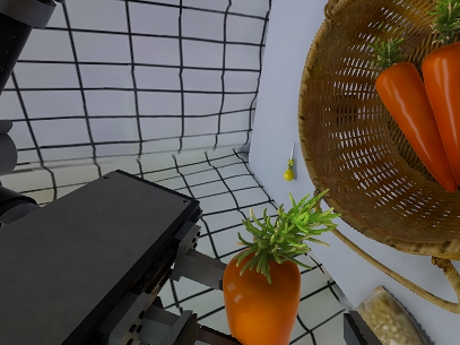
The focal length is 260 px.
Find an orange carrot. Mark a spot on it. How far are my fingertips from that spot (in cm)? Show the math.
Where the fingertips would meet: pixel (270, 324), depth: about 13.1 cm
Orange carrot: pixel (251, 302), depth: about 13.8 cm
Ahead = object depth - fingertip depth = 13.8 - 13.1 = 0.7 cm
Right of the fingertips: about -1.0 cm
Down from the fingertips: about -0.8 cm
Distance = sqrt(ahead^2 + right^2 + down^2) = sqrt(0.7^2 + (-1.0)^2 + (-0.8)^2) = 1.5 cm
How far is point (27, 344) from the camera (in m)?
0.110
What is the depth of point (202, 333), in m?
0.152
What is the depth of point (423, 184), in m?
0.303
